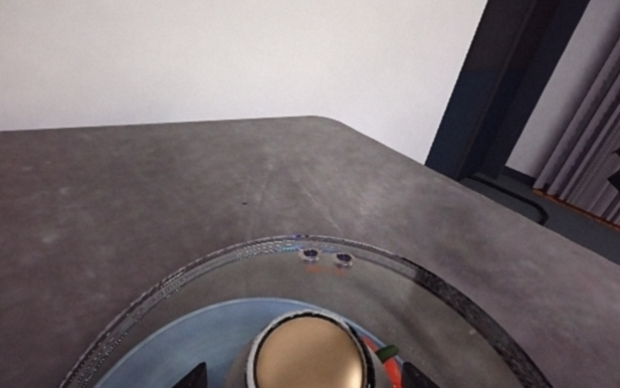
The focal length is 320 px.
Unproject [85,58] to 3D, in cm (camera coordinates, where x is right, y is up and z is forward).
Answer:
(-32.4, 19.6, 44.2)

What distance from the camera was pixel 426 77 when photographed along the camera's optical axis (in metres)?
0.968

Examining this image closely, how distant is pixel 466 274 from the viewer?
34.3cm

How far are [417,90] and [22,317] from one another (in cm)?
100.2

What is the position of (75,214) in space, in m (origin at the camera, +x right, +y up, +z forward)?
(-0.231, -0.020, 0.307)

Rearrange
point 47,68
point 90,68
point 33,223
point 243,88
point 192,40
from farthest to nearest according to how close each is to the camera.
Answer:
point 243,88 > point 192,40 > point 90,68 > point 47,68 > point 33,223

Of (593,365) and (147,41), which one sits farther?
(147,41)

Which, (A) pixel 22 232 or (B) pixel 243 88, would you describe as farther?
(B) pixel 243 88

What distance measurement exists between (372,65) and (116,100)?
23.04 inches

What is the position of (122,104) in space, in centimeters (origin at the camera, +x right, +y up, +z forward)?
(-30.4, 14.6, 50.0)

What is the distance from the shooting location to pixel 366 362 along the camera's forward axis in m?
0.115

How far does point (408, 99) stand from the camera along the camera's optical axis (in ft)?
3.167

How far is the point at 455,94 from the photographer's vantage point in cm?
141.8

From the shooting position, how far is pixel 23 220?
28.7 centimetres

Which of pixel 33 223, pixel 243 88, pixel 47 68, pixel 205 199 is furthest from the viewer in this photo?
pixel 243 88

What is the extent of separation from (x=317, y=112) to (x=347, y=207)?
16.24 inches

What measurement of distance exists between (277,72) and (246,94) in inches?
3.19

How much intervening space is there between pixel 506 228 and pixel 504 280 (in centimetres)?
12.5

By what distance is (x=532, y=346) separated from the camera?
0.278 metres

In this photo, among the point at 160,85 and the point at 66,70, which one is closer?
the point at 66,70

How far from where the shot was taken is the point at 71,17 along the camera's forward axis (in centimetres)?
41.1

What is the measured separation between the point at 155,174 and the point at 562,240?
0.542 meters

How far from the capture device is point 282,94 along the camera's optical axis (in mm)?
682
